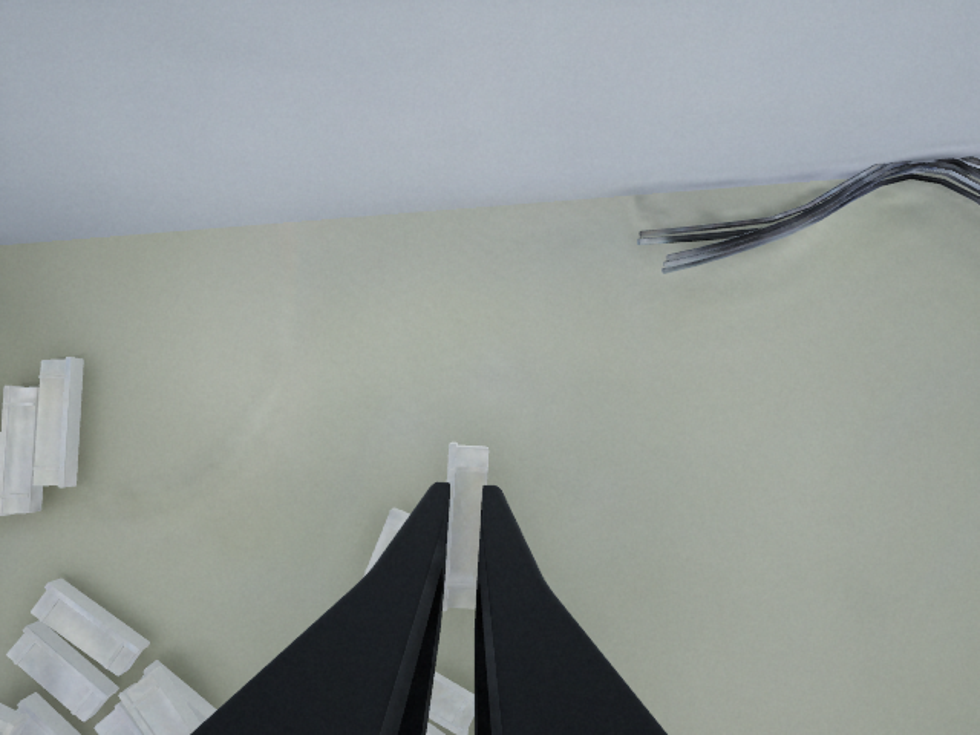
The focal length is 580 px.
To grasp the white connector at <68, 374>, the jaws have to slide left.
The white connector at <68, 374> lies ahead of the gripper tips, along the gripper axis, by 0.037 m.
